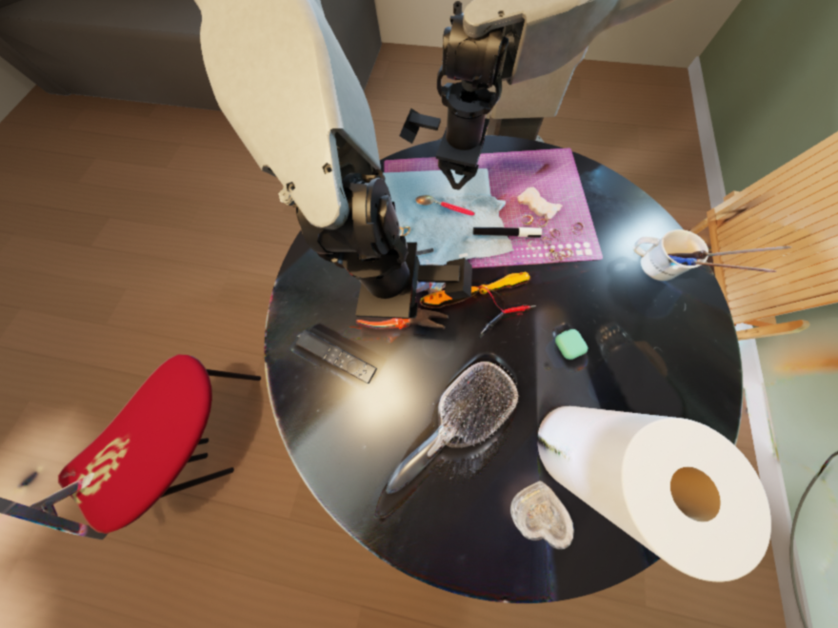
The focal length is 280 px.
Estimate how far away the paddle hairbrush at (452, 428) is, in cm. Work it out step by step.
True span ~ 27.0 cm
Opposite edges: (387, 493), (507, 374)
Apparent span = sqrt((507 - 387)**2 + (493 - 374)**2) = 169 px
Distance = focal length * true span / apparent span = 280 * 27.0 / 169 = 44.7 cm
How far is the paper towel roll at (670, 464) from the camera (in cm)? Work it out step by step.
True span ~ 12.6 cm
Opposite edges: (623, 529), (701, 423)
Apparent span = sqrt((701 - 623)**2 + (529 - 423)**2) = 132 px
Distance = focal length * true span / apparent span = 280 * 12.6 / 132 = 26.7 cm
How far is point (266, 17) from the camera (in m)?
0.187
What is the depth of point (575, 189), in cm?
63.9
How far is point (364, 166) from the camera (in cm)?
27.0
